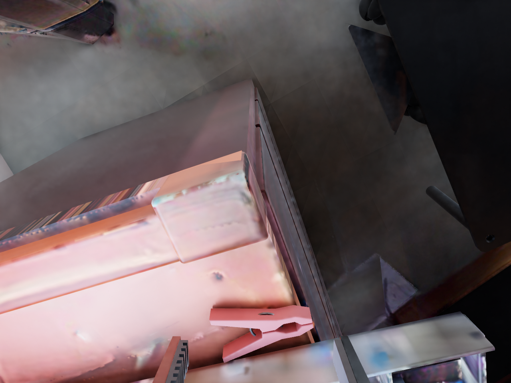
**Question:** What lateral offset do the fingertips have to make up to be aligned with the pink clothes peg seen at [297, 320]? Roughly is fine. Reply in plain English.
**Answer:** Taken left-right from the claw, the pink clothes peg seen at [297, 320] is located 2 centimeters to the right.

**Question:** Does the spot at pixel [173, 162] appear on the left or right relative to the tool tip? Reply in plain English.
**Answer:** Relative to the end effector, the spot at pixel [173, 162] falls on the left.

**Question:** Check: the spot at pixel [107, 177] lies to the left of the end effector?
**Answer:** yes

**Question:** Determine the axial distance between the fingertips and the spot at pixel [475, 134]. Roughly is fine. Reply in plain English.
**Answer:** Measured along the approach axis, the fingertips are short of the spot at pixel [475, 134] by 32 centimeters.

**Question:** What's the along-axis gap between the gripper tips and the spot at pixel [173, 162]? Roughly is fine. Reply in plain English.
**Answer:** Along where the gripper points, the separation between its tips and the spot at pixel [173, 162] is 13 centimeters.

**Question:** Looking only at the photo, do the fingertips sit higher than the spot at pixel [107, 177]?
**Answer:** No.

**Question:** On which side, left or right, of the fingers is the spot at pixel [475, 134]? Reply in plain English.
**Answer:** In this image, the spot at pixel [475, 134] sits on the gripper's right.

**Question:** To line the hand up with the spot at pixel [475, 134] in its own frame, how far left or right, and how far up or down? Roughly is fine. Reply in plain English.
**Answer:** The in-plane displacement from the gripper axis to the spot at pixel [475, 134] amounts to 27 centimeters to the right and 8 centimeters up.

